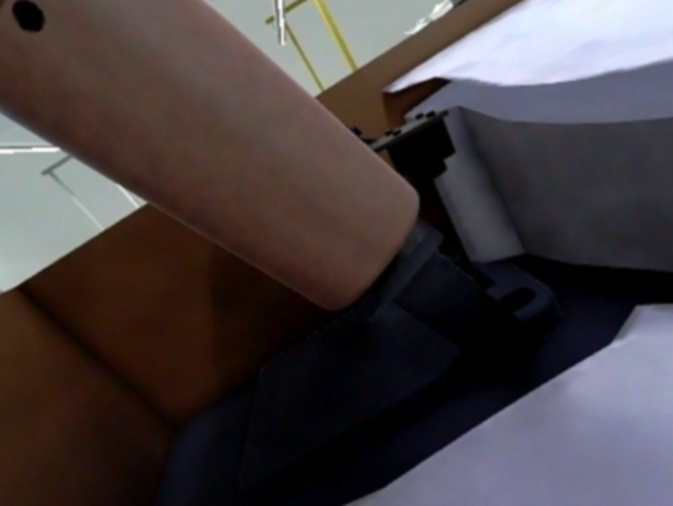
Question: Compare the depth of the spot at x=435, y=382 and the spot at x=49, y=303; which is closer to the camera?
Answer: the spot at x=435, y=382

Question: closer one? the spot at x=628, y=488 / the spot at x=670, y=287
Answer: the spot at x=628, y=488

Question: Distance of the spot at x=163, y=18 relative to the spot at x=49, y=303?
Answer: 0.280 m

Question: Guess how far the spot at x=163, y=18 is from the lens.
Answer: 0.083 m

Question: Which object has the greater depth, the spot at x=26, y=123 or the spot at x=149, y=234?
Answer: the spot at x=149, y=234

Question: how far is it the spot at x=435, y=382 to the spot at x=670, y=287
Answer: 0.122 m

